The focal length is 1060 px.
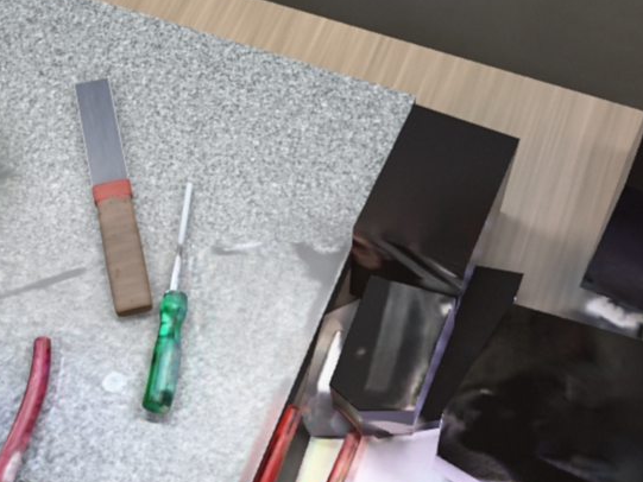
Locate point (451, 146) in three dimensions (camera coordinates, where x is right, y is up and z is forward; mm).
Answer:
(96, 70, 782)

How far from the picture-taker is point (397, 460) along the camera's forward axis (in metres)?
0.765

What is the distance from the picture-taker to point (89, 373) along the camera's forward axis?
0.784 meters

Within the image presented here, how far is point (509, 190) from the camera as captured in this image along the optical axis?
0.882 meters

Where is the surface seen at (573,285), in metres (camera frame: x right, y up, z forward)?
(0.200, -0.035, 0.838)

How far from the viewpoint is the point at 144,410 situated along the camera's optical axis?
0.769 metres

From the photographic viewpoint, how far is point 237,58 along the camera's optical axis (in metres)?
0.915

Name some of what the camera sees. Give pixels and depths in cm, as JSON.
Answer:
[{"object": "green screwdriver", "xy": [165, 378], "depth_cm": 75.9}, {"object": "small black box", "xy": [429, 330], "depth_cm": 72.7}]

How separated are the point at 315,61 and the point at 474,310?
0.943 feet

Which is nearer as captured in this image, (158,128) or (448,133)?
(448,133)

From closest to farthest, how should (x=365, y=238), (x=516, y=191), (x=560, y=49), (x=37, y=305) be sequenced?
(x=365, y=238) → (x=37, y=305) → (x=516, y=191) → (x=560, y=49)

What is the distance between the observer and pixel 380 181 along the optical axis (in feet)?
2.516

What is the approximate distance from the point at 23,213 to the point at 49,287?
0.234 ft

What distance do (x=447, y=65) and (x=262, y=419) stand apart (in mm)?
371

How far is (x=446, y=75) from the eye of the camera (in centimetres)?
93.9

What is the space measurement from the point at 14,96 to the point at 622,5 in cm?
76.5

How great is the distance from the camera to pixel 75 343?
0.795 m

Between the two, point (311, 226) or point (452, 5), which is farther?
point (452, 5)
